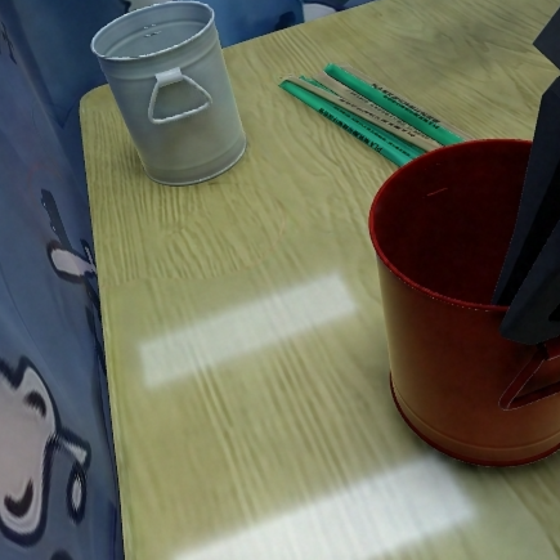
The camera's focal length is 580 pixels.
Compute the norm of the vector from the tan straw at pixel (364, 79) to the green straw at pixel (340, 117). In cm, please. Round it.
7 cm
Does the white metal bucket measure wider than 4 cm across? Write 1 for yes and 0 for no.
1
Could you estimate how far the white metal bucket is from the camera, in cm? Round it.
43 cm
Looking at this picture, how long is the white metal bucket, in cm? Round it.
15 cm
